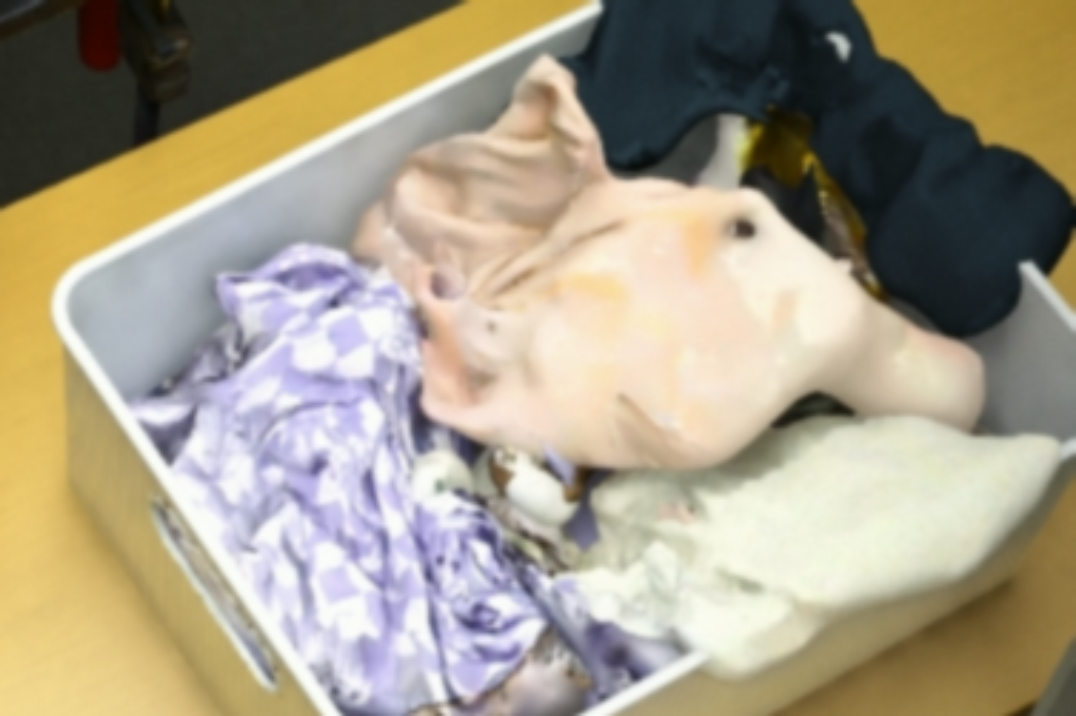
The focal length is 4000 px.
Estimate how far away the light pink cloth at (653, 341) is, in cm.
170.7
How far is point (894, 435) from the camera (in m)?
1.707
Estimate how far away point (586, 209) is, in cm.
170.7
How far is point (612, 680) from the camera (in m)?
1.656
